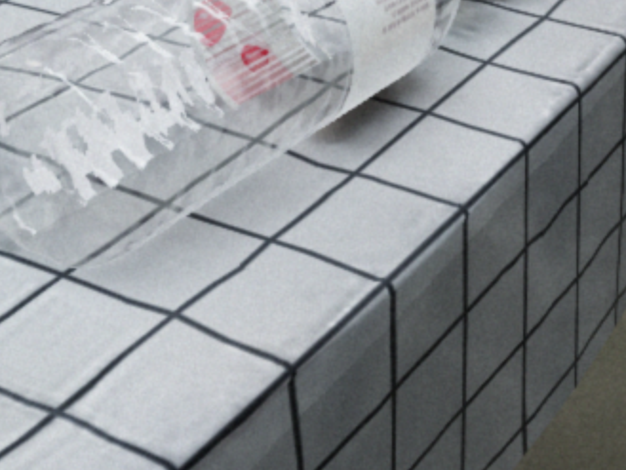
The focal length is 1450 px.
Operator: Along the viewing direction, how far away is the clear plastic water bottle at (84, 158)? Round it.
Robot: 37 centimeters
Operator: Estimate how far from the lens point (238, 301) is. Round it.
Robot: 39 centimeters
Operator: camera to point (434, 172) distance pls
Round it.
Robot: 45 centimeters
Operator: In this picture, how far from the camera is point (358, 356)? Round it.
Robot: 39 centimeters
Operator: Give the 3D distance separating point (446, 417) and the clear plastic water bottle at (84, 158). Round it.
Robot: 15 centimeters
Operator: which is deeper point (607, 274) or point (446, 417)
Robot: point (607, 274)
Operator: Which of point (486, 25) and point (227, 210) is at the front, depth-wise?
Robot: point (227, 210)
